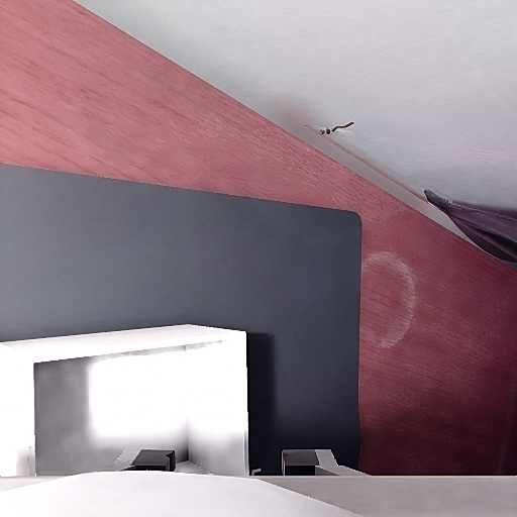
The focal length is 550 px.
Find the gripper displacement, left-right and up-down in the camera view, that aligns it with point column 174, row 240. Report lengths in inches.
1.6 inches to the left, 3.2 inches up

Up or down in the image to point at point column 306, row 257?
up

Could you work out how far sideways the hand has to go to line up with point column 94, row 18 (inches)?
3.2 inches to the left

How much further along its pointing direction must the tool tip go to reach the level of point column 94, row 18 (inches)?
5.3 inches

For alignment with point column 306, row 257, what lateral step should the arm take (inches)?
1.7 inches to the right

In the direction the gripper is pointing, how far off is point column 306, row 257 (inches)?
8.7 inches

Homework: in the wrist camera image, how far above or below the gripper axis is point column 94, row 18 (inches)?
8.0 inches up

